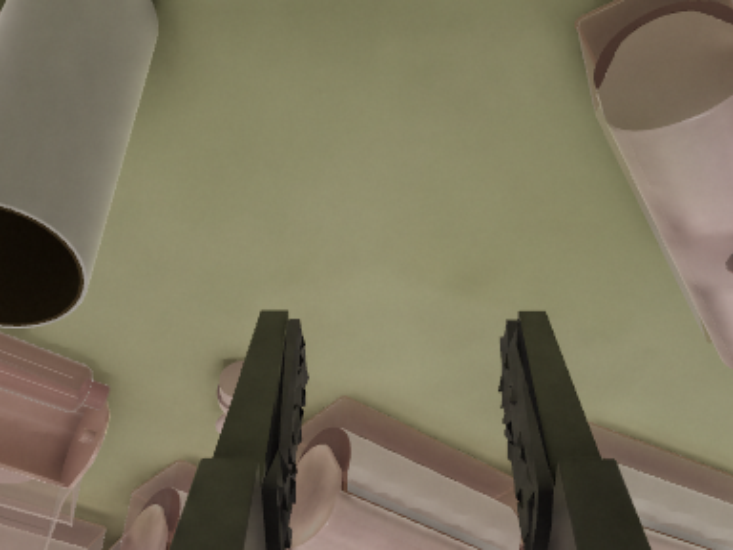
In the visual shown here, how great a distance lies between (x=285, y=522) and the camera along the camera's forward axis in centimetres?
12.8

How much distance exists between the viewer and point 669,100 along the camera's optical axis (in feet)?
0.78

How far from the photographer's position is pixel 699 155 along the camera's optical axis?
237mm

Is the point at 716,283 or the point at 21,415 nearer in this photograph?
the point at 716,283

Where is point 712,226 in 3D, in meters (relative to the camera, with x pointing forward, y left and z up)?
(0.255, -0.092, 0.013)

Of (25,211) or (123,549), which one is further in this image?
(123,549)

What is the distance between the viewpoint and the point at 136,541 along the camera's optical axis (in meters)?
0.44

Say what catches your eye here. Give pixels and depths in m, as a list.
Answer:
- white cylinder (41, 140): 0.214 m

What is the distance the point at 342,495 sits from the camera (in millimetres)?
382

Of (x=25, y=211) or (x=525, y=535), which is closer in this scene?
(x=525, y=535)

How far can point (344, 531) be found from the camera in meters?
0.38

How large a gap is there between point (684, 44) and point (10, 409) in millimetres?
303

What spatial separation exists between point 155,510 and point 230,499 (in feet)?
1.13

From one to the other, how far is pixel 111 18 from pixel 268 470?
0.546ft

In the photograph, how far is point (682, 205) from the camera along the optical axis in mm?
252

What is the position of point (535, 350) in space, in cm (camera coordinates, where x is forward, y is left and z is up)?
(14.6, -2.6, -1.1)

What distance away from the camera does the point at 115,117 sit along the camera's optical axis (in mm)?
239

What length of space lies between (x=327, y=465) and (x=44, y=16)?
218 mm
